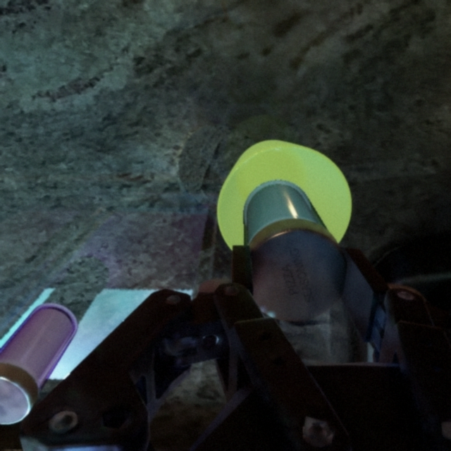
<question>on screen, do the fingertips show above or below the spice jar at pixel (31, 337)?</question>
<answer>Above.</answer>
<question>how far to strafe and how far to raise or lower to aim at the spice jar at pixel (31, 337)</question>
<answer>18.1 centimeters left / 10.9 centimeters down.</answer>
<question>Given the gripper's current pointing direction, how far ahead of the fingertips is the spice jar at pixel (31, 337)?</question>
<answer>9.0 centimeters.</answer>
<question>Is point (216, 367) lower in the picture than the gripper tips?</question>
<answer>Yes.</answer>
